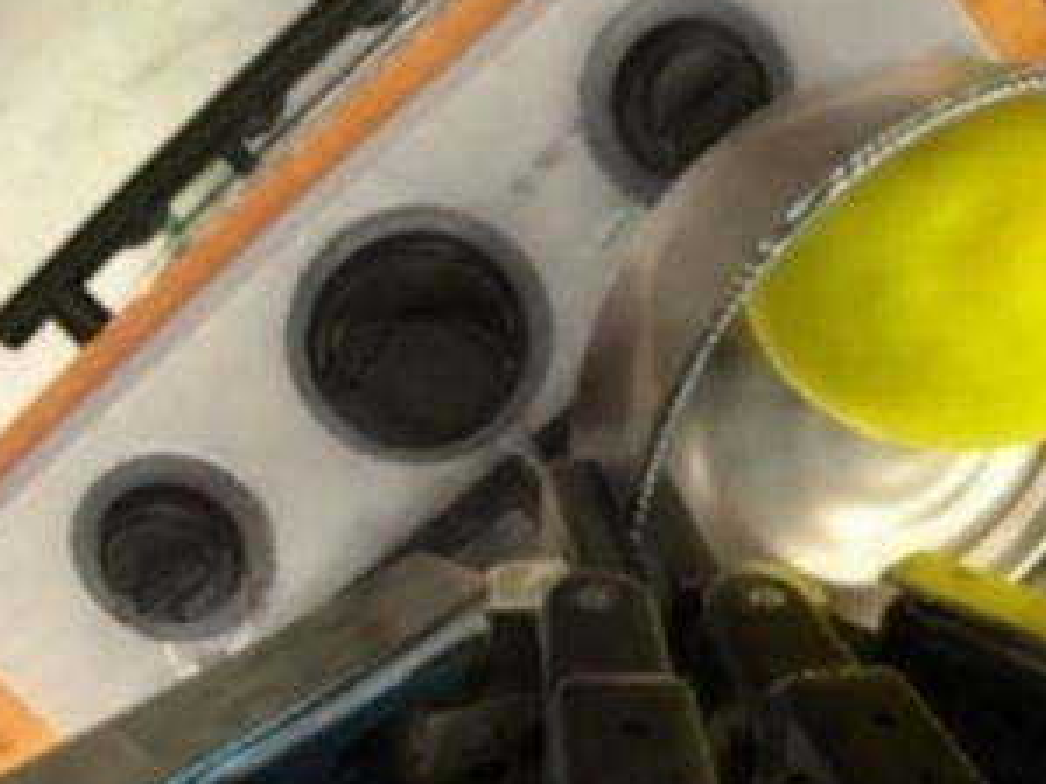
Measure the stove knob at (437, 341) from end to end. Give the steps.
Actual span: about 4.9 cm
Endpoints: (305, 341), (528, 341)
Span in the image = 528 - 305 = 223 px
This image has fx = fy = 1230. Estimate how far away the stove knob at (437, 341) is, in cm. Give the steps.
Distance = focal length * actual span / span in the image = 1230 * 4.9 / 223 = 27.0 cm
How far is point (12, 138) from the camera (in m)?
0.848
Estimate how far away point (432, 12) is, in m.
0.553
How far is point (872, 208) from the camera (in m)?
0.151
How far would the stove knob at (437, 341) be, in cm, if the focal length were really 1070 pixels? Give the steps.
Distance = focal length * actual span / span in the image = 1070 * 4.9 / 223 = 23.5 cm
